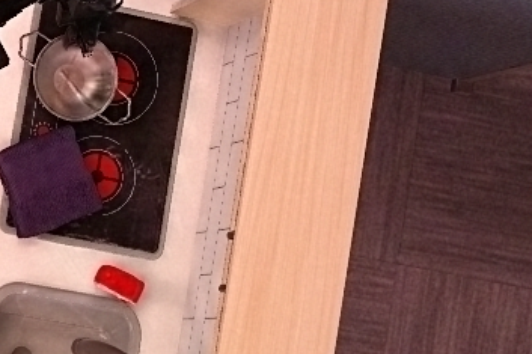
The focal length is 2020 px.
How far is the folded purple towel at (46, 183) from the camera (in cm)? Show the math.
Actual size ≈ 10.3 cm
Opposite edges: (28, 138), (62, 224)
Size in the image = √((62 - 28)² + (224 - 138)²) = 92 px
Distance = focal length × actual size / size in the image = 2020 × 10.3 / 92 = 226.2 cm
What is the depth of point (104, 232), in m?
2.288
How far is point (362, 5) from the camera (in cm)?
190.7
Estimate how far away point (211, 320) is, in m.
2.218
